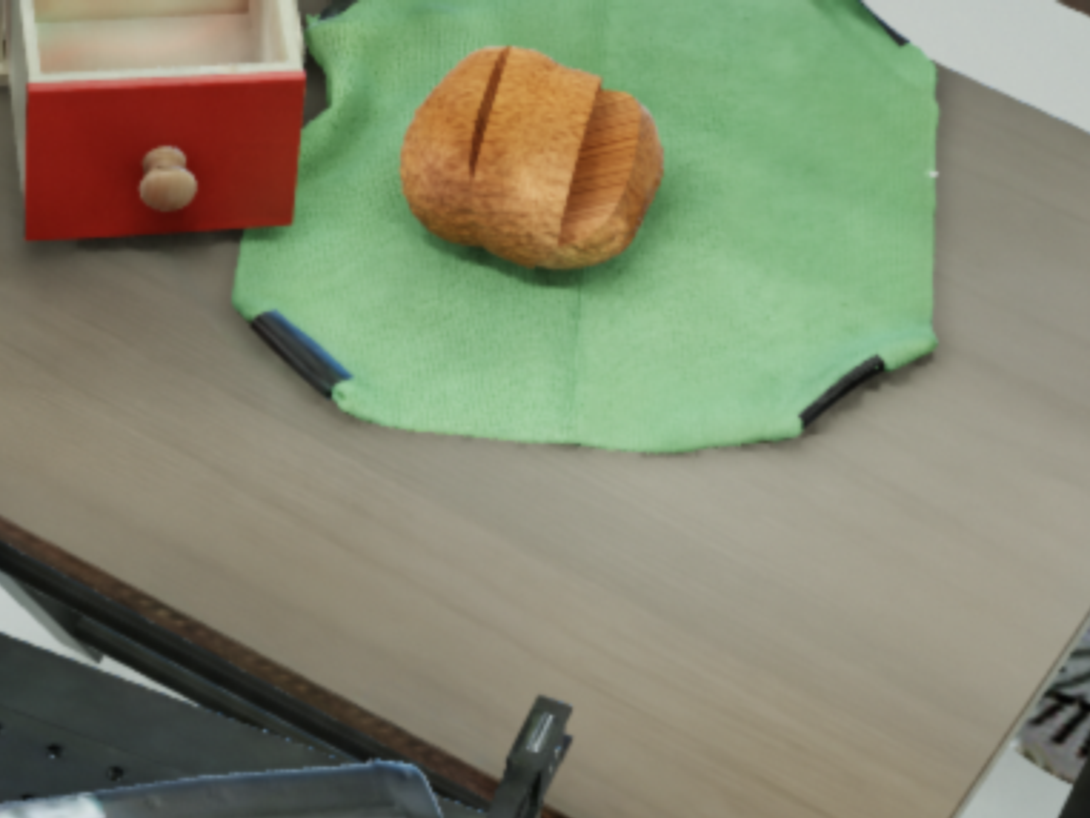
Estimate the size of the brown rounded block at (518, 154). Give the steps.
Actual span ≈ 10.7 cm
Opposite edges: (412, 119), (653, 200)
Span in the image = √((653 - 412)² + (200 - 119)²) = 254 px
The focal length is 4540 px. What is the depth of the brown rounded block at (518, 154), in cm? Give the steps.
Depth = focal length × actual span / span in the image = 4540 × 10.7 / 254 = 191.3 cm
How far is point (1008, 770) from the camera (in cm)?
266.7
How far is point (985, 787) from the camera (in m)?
2.659
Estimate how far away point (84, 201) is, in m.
1.902
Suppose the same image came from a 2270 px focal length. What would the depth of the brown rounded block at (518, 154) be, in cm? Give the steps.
Depth = focal length × actual span / span in the image = 2270 × 10.7 / 254 = 95.6 cm
